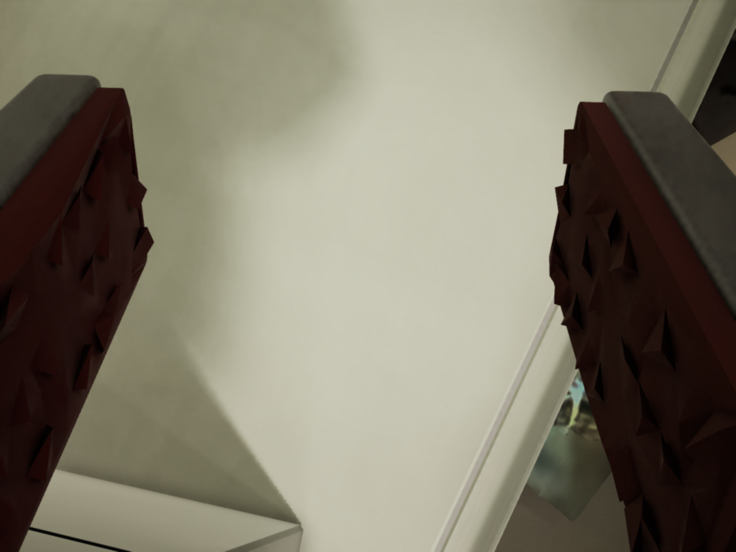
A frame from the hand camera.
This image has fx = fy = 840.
### Tell me the distance from the viewpoint to the surface at [97, 185]. Use inches. Reply in plain English.
Somewhere near 2.4 inches.

### Estimate the distance from the camera to the surface at [175, 533]. Use inches. Reply in plain English.
Approximately 7.9 inches.

### Find the real distance, not the image one, between the surface at [15, 516] and the surface at [97, 185]. Use inches. Reply in plain English.
Somewhere around 0.9 inches.

### Does the surface at [680, 328] fall at a range of less than 4 inches from the camera? Answer yes or no.
Yes.

### dist the surface at [38, 481] to the surface at [11, 126]? Use inches. Reply in plain English.
Looks like 1.0 inches.

### How far does the camera sit from the surface at [38, 481]? Use inches. Reply in plain English.
I'd estimate 2.1 inches.

